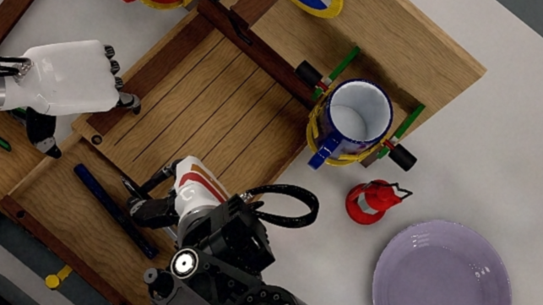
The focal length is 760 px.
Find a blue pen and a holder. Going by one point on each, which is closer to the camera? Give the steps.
Blue pen: at (104, 198), depth ≈ 95.0 cm
Holder: at (303, 72), depth ≈ 80.1 cm
Compare the depths: 80.1 < 95.0
Closer to the camera: holder
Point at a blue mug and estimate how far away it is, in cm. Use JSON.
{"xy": [355, 110], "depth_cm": 88.4}
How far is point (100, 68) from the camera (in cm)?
85.1
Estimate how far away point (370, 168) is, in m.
1.066
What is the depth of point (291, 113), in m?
1.002
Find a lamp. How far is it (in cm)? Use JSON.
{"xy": [365, 197], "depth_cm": 98.0}
